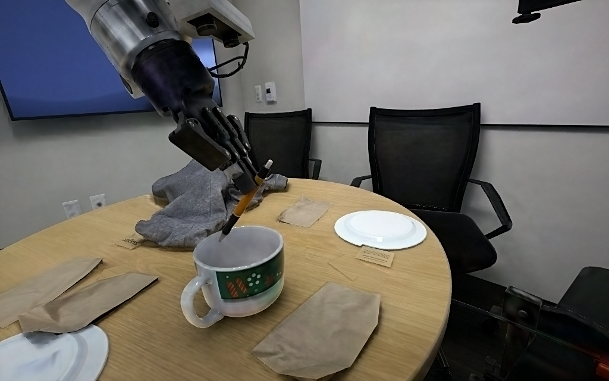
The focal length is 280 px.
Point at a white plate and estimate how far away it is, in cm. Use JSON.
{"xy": [397, 227], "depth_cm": 57.2}
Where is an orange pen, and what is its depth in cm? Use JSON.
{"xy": [261, 179], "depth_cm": 33.6}
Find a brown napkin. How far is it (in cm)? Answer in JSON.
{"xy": [335, 322], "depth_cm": 35.4}
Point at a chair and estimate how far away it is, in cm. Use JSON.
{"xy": [420, 146], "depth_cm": 125.3}
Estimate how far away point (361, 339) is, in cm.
32.3
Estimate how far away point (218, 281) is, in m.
0.331
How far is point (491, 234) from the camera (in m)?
1.038
